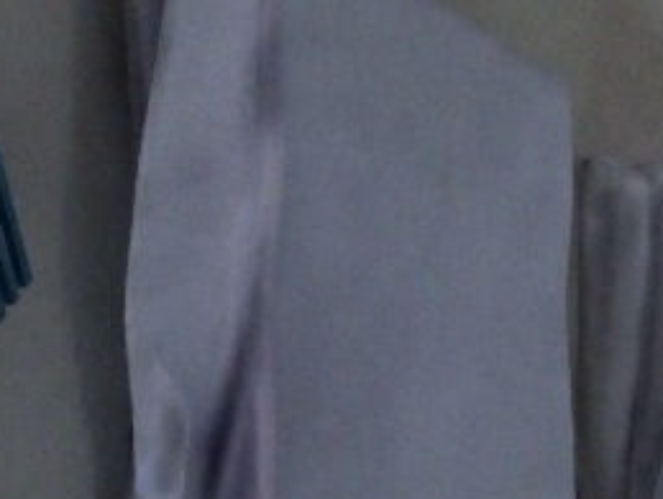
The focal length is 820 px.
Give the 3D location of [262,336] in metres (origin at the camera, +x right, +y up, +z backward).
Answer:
(-0.017, -0.022, -0.203)

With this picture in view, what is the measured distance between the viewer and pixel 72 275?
20.3cm

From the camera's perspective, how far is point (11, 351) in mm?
189

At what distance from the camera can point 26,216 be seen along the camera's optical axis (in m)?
0.20

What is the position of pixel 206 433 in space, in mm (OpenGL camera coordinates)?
(-31, -47, -203)

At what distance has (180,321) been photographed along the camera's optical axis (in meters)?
0.19

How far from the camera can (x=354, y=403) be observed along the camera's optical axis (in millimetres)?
220

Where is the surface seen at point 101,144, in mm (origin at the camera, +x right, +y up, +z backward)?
(-57, 25, -212)

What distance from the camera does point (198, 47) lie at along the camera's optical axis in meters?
0.19

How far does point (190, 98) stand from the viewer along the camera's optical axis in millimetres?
190

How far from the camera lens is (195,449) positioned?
20.2 cm

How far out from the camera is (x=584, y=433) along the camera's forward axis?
1.416 ft
